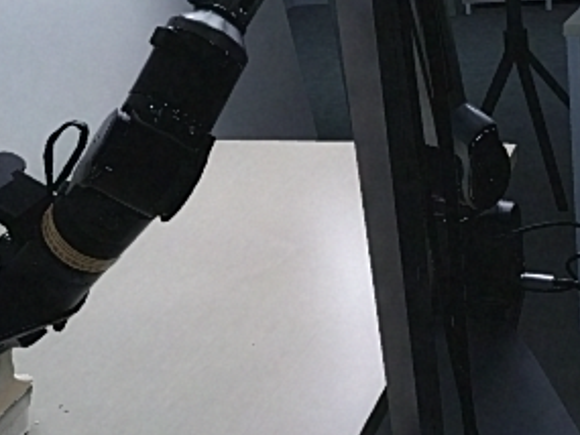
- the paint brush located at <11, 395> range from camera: 0.756 metres.
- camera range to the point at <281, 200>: 1.191 metres.
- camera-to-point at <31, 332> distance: 0.625 metres.
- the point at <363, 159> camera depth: 0.435 metres.
